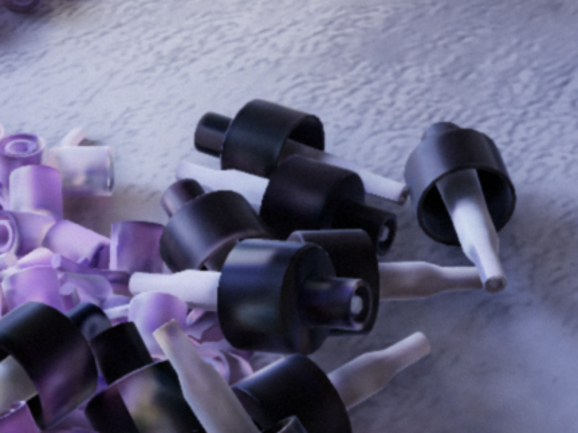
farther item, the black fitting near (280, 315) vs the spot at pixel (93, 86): The spot at pixel (93, 86).
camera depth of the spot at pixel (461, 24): 683 mm.
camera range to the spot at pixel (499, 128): 633 mm.
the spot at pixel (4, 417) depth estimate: 472 mm.
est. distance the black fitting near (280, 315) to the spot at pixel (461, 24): 213 mm.
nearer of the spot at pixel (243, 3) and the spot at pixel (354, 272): The spot at pixel (354, 272).
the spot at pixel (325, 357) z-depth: 550 mm.
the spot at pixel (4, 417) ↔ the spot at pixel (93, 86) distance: 216 mm.
